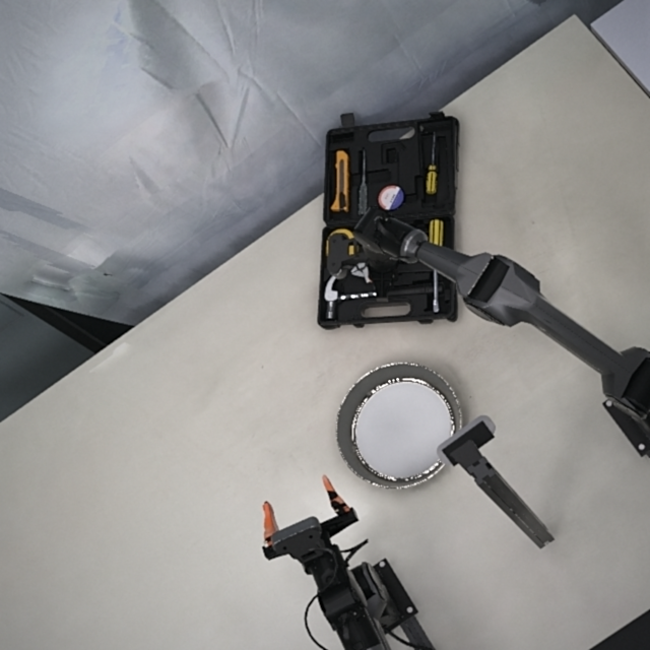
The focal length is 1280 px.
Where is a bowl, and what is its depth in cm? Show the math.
Position in the image: (398, 455)
Opposite edges: (371, 484), (423, 365)
Apparent span = sqrt((423 - 371)**2 + (484 - 365)**2) = 130 px
Actual span ~ 23.4 cm
Distance from the camera = focal length * actual span / apparent span = 1280 * 23.4 / 130 = 230.4 cm
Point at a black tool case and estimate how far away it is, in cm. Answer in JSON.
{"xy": [407, 154], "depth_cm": 247.9}
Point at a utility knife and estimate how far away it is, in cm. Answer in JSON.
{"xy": [344, 157], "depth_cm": 252.2}
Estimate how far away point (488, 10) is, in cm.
249.9
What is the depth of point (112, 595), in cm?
240.7
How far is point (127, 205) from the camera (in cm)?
241.2
